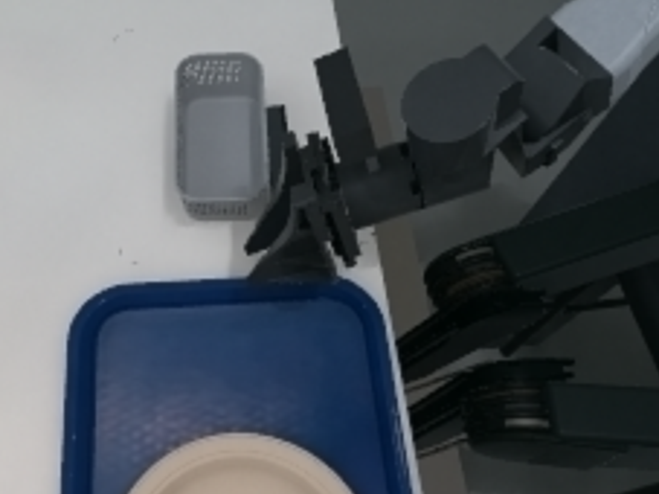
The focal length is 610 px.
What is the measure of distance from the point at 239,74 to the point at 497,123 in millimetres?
347

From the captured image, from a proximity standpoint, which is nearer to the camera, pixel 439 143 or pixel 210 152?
pixel 439 143

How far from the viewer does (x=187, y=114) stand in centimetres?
71.3

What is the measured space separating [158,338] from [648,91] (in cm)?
72.7

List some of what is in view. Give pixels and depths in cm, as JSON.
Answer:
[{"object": "blue tray", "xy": [143, 396], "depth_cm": 53.8}, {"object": "gray plastic basket", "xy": [207, 132], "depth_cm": 70.5}]

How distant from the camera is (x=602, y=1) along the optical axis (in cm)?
48.9

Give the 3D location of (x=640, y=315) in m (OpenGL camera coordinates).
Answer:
(0.436, -0.111, -1.008)

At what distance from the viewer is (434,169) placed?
45.9 cm

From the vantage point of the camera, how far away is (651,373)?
148.5cm

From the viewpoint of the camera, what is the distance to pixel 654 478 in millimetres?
1362

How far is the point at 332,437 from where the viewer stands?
549 mm

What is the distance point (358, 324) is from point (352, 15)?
1.504 meters

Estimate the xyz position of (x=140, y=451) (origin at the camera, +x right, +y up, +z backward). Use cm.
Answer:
(-17.3, -18.5, -51.1)

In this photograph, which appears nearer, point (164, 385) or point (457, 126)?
point (457, 126)

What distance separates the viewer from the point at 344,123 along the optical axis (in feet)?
1.391

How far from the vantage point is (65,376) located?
522mm

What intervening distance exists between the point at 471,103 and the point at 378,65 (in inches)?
58.11
